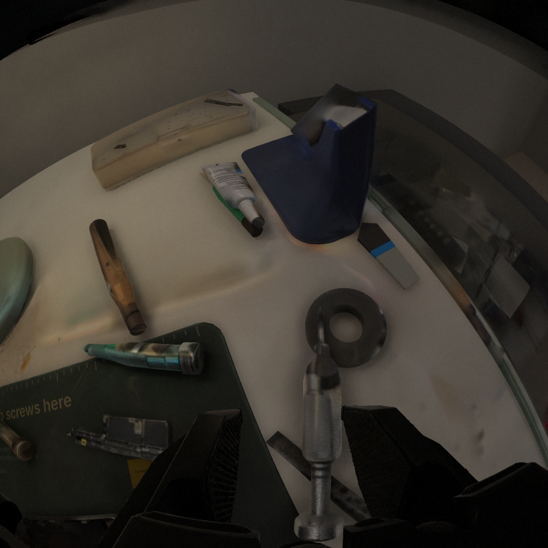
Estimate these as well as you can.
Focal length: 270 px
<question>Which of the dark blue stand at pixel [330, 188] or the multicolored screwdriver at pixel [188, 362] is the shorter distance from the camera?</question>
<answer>the multicolored screwdriver</answer>
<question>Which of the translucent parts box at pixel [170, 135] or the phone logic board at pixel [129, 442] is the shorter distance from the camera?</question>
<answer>the phone logic board</answer>
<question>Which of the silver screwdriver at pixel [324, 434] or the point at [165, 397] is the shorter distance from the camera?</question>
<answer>the silver screwdriver at pixel [324, 434]</answer>
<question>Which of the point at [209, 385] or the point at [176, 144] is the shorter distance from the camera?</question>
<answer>the point at [209, 385]</answer>
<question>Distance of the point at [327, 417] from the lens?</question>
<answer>approximately 11.1 cm</answer>
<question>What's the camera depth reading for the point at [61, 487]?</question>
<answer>approximately 9.4 cm</answer>
